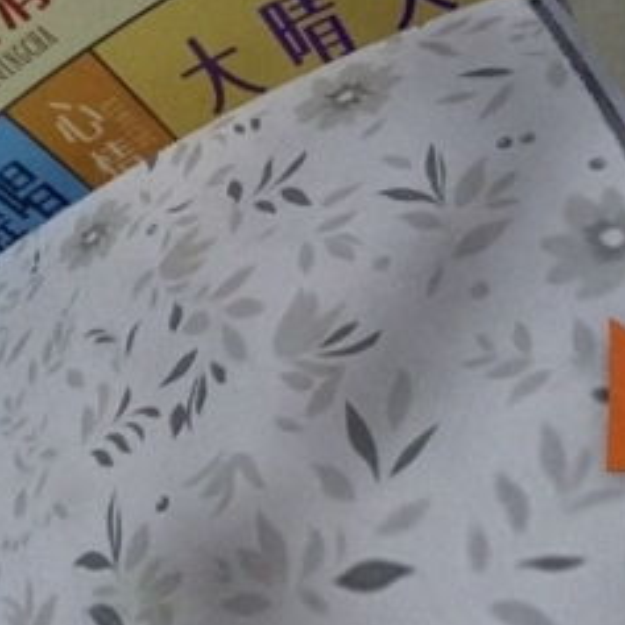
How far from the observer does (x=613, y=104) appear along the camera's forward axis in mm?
356

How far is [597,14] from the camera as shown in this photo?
145.2cm

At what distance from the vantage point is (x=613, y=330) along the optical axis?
0.854ft

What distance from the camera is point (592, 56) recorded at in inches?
15.10
